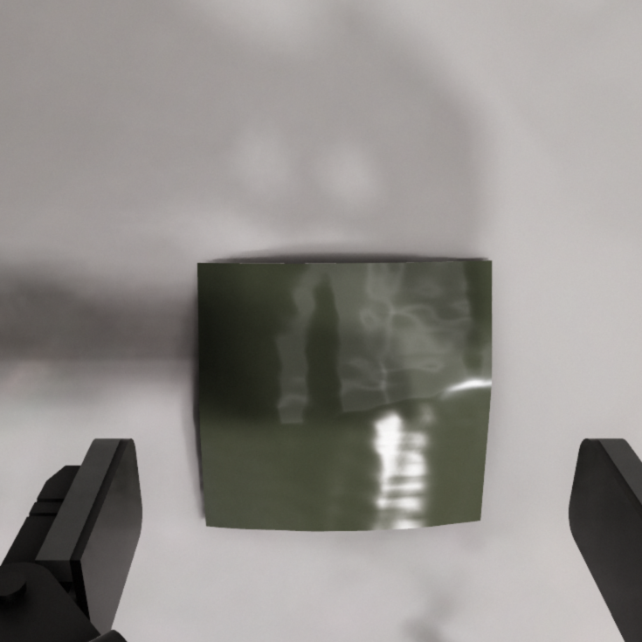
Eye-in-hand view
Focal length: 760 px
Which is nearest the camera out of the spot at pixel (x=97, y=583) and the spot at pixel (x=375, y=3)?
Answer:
The spot at pixel (x=97, y=583) is closer.
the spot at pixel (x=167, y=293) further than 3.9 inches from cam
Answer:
Yep
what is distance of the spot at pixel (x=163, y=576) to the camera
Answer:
About 7.8 inches from the camera.
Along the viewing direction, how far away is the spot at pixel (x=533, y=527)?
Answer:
That's 7.8 inches.
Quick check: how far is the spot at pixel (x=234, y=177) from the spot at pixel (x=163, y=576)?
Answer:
Around 4.2 inches, point to point.
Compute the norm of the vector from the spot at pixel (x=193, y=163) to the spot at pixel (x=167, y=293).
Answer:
roughly 1.3 inches
